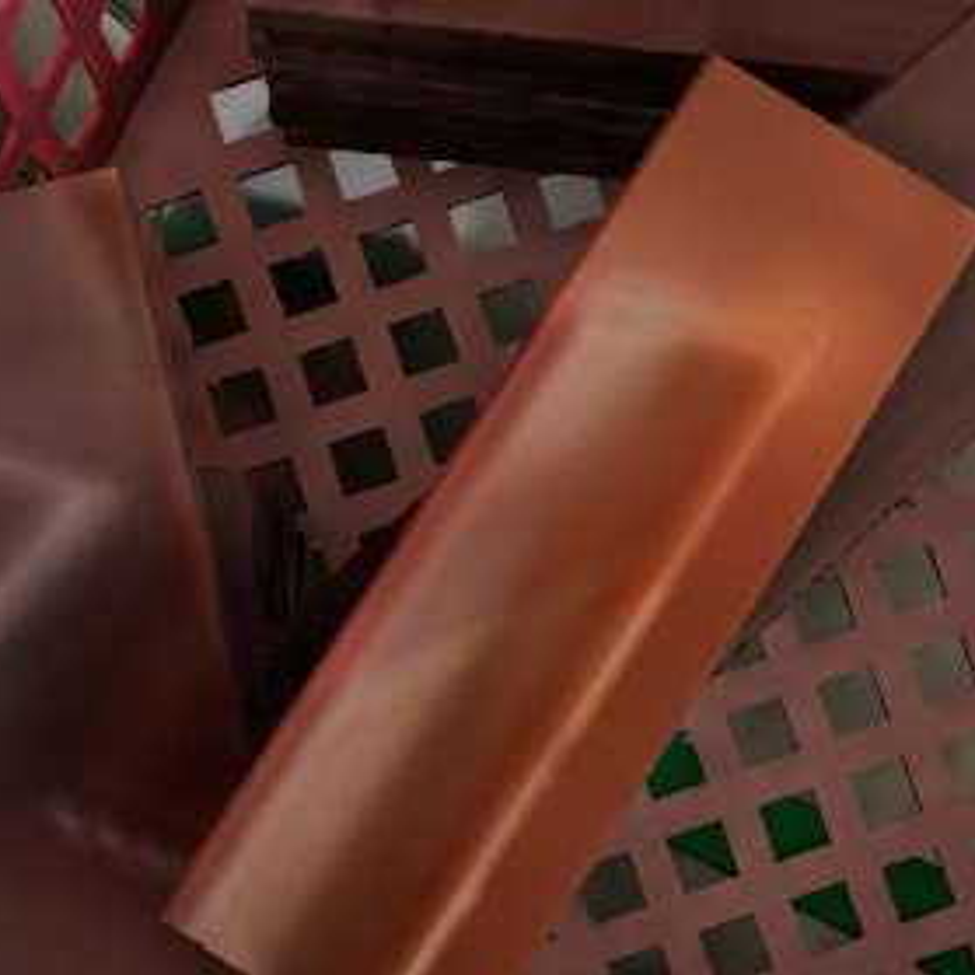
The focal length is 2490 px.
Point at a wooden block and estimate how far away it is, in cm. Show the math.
Position in the image: (344, 868)
Opposite edges: (434, 483), (719, 662)
Size in the image = sqrt((719 - 434)^2 + (662 - 483)^2) = 337 px
Physical size ≈ 4.7 cm
Distance from the camera = focal length * physical size / size in the image = 2490 * 4.7 / 337 = 34.7 cm
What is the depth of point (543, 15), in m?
0.435
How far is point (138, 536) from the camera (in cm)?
37.3
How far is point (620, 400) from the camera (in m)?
0.352
